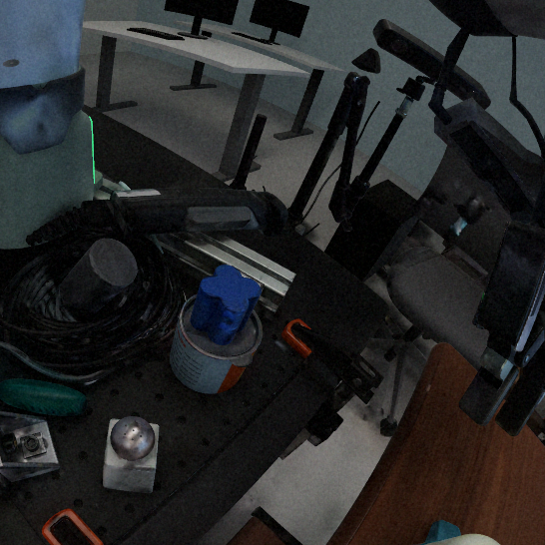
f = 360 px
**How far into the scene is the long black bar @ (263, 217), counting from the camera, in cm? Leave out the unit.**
39.1

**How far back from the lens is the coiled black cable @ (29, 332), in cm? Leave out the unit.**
20.5

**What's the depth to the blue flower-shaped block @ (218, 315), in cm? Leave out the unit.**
23.7

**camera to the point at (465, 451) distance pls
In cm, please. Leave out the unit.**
28.6

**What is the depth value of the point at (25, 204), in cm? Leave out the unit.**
23.8

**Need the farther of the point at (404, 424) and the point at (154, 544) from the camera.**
point at (404, 424)

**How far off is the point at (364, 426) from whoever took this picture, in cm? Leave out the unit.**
118.8

